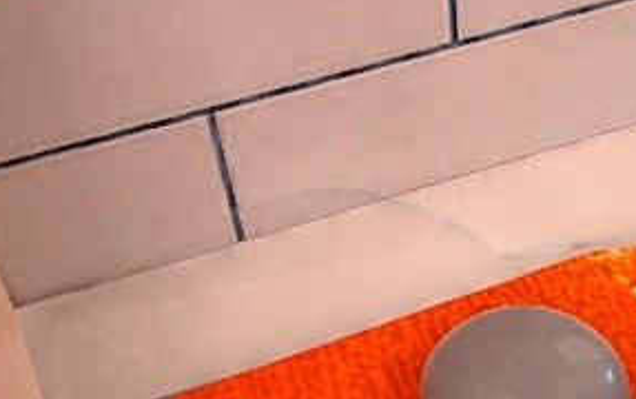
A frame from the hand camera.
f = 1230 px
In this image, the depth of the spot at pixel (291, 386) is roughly 217 millimeters.
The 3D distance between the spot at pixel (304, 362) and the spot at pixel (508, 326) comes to 41 millimeters.
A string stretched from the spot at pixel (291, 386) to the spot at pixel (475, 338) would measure 37 millimeters.
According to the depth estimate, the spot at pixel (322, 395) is 215 millimeters from the camera.
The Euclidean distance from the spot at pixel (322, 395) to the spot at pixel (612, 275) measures 59 millimeters.
